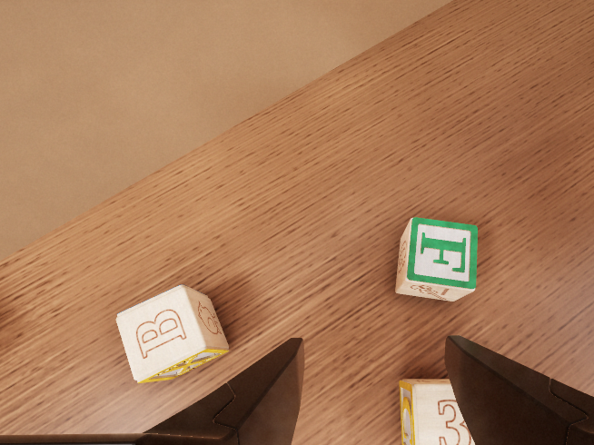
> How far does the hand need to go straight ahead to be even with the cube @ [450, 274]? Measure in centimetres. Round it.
4 centimetres.
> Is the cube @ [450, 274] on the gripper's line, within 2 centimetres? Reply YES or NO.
NO.
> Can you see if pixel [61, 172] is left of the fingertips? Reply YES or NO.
YES.
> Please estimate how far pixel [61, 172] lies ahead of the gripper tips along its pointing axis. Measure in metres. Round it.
0.06 metres.
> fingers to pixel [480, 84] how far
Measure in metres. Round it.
0.19 metres.
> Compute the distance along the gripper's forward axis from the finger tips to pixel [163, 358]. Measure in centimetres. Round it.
2 centimetres.
